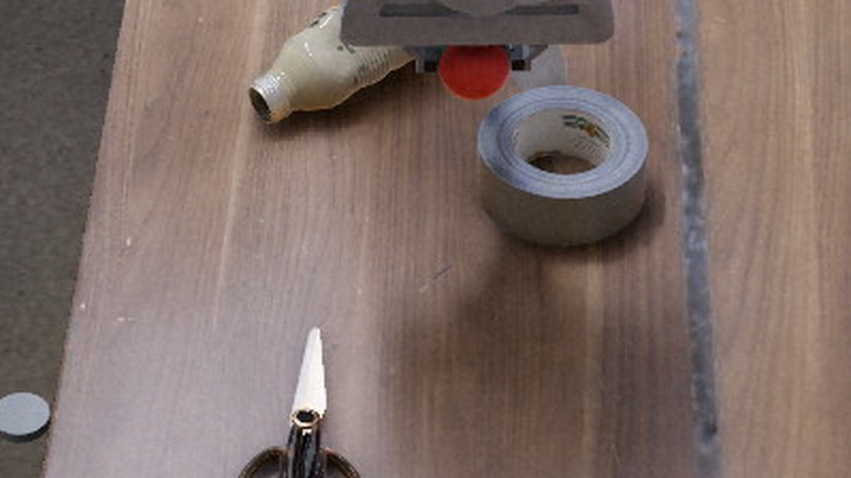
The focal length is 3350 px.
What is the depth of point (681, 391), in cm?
248.4
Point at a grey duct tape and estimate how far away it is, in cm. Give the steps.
Location: (568, 112)
Endpoints: (493, 106), (628, 222)
Size in pixels = sqrt((628 - 493)^2 + (222 - 106)^2) = 178 px
Actual size: about 14.2 cm
Depth = focal length * actual size / size in pixels = 3350 * 14.2 / 178 = 267.2 cm
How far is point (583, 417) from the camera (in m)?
2.46
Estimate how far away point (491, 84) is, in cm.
246.7
